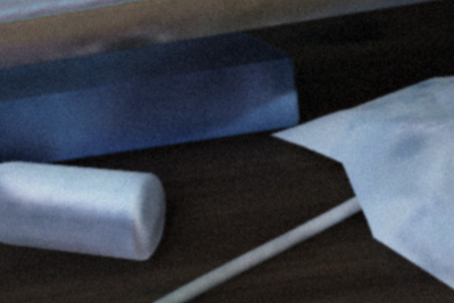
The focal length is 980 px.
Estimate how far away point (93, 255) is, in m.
0.321
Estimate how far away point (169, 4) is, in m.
0.274
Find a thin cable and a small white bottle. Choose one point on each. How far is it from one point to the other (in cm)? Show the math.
Thin cable: pixel (324, 222), depth ≈ 30.8 cm
Small white bottle: pixel (4, 207), depth ≈ 31.4 cm
Difference across the image ≈ 10.2 cm
Depth difference = 31.4 − 30.8 = 0.6 cm
Distance = √(difference across the image² + depth difference²) = √(10.2² + 0.6²) = 10.2 cm
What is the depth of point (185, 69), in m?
0.350
